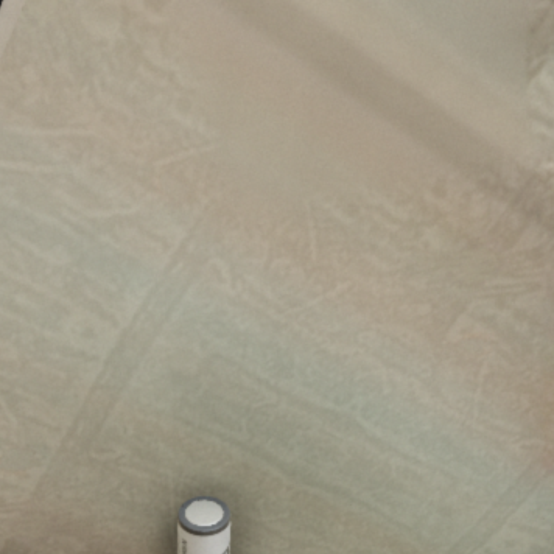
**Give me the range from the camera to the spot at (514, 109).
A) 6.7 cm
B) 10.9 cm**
B

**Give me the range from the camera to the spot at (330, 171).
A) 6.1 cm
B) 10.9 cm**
B

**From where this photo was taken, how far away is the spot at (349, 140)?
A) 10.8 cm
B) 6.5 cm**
A

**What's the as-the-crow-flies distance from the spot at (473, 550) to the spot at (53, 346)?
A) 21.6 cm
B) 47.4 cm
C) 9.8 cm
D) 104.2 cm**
C

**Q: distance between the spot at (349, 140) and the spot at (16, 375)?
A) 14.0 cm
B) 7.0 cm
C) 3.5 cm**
B

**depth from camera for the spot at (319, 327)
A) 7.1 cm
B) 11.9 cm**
B

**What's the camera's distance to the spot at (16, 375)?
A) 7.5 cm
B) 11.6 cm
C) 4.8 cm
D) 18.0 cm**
B

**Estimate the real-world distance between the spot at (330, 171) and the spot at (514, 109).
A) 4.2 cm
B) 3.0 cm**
B

